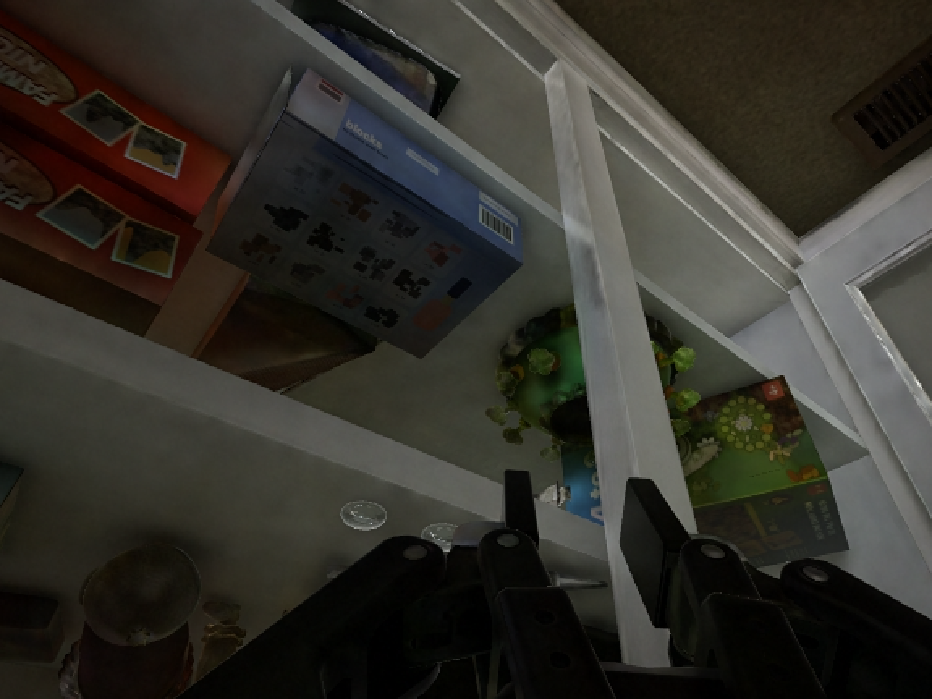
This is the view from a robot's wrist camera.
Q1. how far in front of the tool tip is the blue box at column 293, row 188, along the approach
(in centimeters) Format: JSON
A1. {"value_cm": 25.1}

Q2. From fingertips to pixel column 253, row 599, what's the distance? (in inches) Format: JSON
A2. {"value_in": 9.9}

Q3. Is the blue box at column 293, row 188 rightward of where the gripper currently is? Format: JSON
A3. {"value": false}

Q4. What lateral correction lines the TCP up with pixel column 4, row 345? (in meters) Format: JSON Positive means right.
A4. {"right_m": -0.169}

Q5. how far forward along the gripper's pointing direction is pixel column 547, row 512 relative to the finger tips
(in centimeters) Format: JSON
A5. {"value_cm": 11.1}

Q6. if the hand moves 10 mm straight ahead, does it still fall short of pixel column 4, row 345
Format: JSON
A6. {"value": true}

